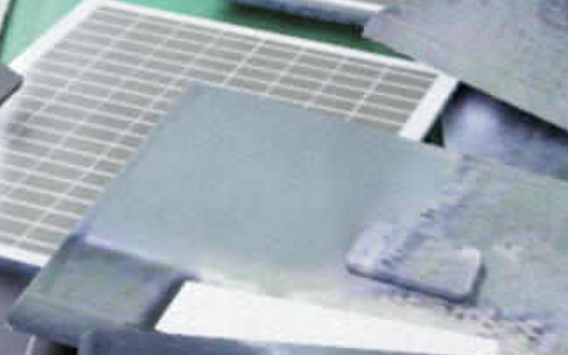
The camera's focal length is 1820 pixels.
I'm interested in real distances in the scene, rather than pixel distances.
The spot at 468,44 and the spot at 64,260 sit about 9.5 in from each other.
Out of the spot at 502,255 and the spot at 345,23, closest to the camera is the spot at 502,255.
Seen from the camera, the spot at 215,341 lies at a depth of 21.4 in.
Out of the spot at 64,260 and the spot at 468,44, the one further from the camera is the spot at 468,44.
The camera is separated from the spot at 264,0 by 32.4 in.
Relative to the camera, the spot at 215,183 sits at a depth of 25.1 in.
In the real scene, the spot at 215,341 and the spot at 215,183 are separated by 4.2 in, point to point.
